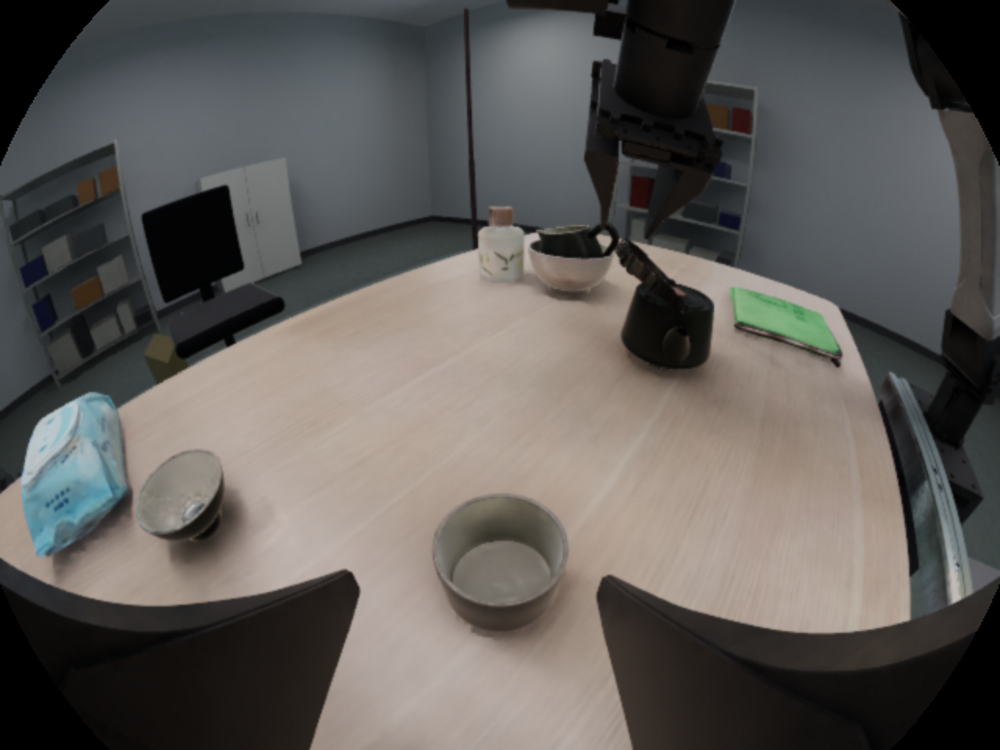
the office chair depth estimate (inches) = 41
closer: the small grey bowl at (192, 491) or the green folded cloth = small grey bowl
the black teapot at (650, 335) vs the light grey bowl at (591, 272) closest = black teapot
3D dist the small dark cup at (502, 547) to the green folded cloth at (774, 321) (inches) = 18
